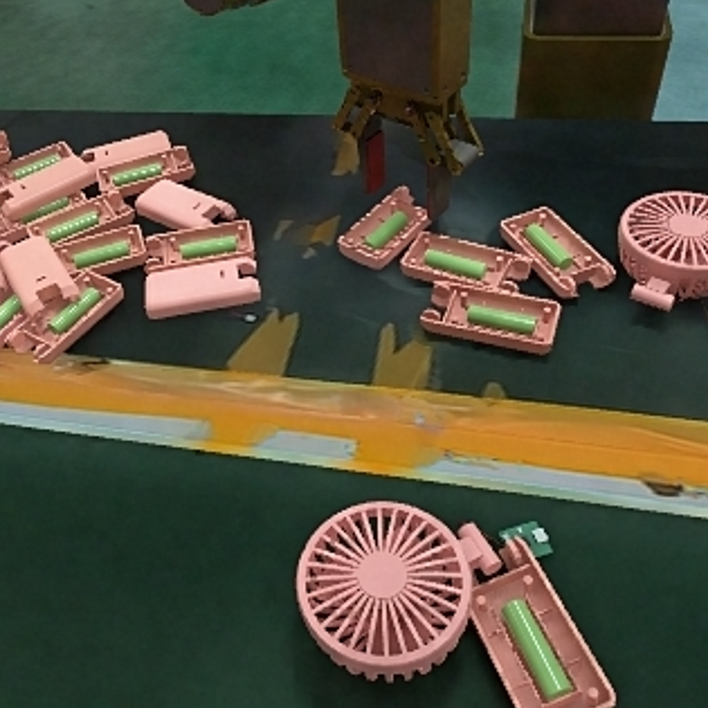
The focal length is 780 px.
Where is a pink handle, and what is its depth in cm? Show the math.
Pixel: (529, 664)
Edge pixels: (494, 664), (570, 619)
Size in pixels = √((570 − 494)² + (664 − 619)²) = 88 px
Physical size ≈ 4.6 cm
Depth = focal length × physical size / size in pixels = 780 × 4.6 / 88 = 40.8 cm
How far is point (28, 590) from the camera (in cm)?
48.4
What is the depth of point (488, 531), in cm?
47.3
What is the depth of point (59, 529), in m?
0.51
